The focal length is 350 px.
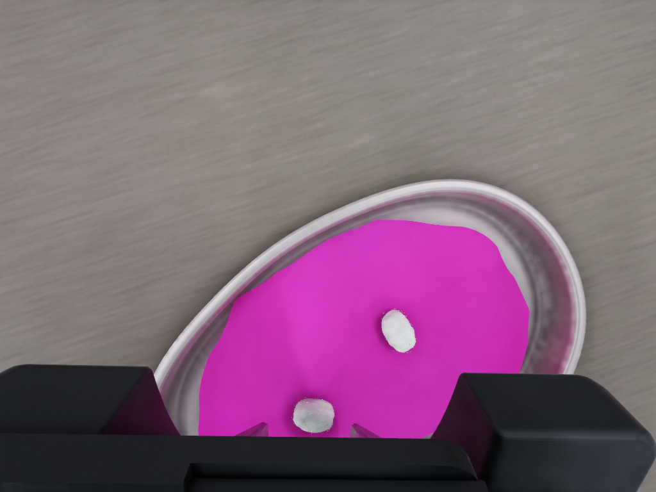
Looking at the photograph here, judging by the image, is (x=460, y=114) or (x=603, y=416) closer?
(x=603, y=416)

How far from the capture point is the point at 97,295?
160mm

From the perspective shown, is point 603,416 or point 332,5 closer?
point 603,416

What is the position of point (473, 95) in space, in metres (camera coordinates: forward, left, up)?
(0.162, -0.067, 0.069)

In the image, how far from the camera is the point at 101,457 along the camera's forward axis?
34 millimetres

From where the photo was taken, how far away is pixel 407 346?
0.152 m

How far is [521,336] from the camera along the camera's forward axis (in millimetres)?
164

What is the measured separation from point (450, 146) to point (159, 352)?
163mm

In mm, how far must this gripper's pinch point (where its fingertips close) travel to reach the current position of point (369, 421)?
32

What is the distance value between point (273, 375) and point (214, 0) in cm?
16.8

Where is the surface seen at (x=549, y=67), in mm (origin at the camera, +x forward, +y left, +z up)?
(163, -102, 82)

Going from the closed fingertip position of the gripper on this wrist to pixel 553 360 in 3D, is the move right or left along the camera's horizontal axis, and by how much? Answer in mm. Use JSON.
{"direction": "right", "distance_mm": 107}

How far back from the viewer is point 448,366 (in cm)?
16.4

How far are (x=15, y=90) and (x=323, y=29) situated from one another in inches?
5.37

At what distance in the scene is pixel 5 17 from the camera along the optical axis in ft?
0.498

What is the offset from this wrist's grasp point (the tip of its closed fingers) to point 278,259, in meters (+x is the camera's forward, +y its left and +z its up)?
(0.010, 0.014, 0.071)

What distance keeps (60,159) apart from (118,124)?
0.098 ft

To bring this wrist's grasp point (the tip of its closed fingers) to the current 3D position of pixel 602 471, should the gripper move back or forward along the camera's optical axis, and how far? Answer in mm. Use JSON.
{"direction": "back", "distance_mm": 104}

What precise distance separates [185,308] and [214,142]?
76 mm

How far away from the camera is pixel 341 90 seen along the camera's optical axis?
0.524 feet

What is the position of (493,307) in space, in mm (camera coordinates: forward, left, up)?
(164, -76, -29)

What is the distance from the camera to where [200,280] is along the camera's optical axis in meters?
0.161

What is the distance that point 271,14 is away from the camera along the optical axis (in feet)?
0.514

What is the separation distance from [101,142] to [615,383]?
26.5cm
